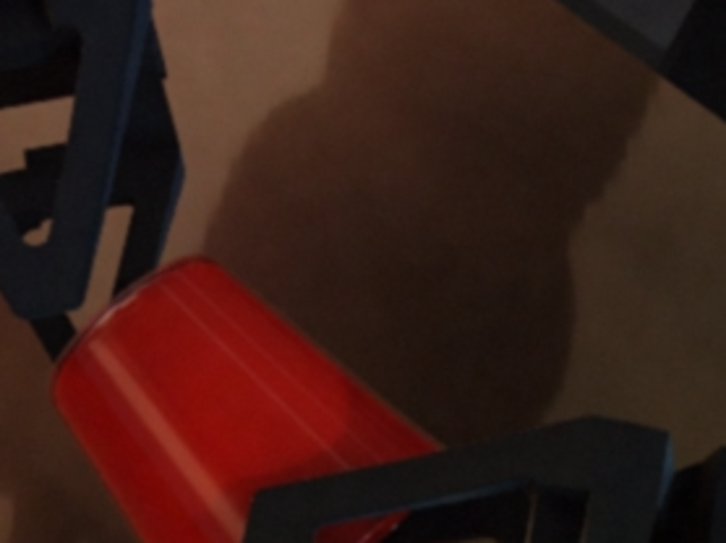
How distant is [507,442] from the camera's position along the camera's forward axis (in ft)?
0.926

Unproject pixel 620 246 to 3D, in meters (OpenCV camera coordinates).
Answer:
(0.115, -0.011, 0.595)

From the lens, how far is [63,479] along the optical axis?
20.53 inches

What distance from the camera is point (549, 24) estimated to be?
2.113 feet

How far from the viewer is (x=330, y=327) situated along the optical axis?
22.10 inches

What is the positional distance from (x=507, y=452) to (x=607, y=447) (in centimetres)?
2.1

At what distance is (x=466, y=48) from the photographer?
24.88 inches

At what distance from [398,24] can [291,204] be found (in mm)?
112

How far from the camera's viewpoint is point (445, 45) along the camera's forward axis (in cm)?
63.1

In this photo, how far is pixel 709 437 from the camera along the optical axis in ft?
1.838

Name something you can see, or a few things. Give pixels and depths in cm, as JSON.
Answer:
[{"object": "red cup", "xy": [184, 429], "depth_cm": 30.5}]

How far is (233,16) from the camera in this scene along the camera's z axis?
0.624 metres

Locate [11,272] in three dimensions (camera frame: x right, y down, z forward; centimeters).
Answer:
(-7.6, 0.0, 29.5)

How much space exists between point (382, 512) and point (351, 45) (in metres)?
0.369

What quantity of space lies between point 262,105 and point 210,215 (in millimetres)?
61
